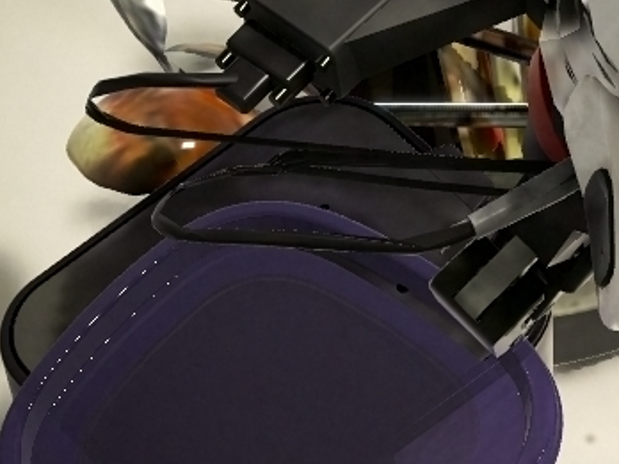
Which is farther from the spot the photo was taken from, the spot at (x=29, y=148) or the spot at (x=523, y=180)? the spot at (x=29, y=148)
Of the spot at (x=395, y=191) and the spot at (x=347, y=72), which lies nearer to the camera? the spot at (x=347, y=72)
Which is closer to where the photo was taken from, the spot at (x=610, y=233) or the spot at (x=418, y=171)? the spot at (x=610, y=233)
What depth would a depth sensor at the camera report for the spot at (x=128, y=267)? 1.35 m
